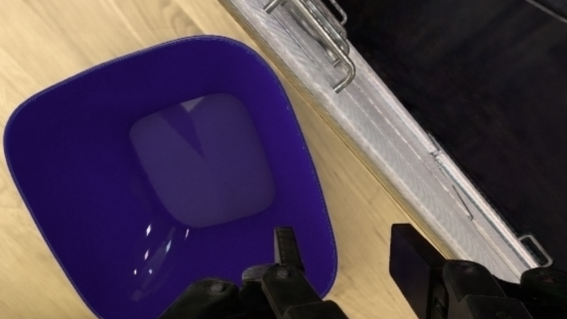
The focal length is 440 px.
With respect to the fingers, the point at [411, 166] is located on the right.
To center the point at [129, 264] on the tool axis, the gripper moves 131 millimetres left and 93 millimetres down.
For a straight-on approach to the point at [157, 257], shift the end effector 111 millimetres left and 93 millimetres down.
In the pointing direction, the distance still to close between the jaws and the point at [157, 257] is 185 millimetres.
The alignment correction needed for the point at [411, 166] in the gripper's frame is 166 millimetres right and 57 millimetres down.
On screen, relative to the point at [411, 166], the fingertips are lower.
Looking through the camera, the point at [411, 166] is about 533 millimetres away.
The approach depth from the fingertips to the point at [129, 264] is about 172 millimetres.
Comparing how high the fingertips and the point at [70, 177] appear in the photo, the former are lower.
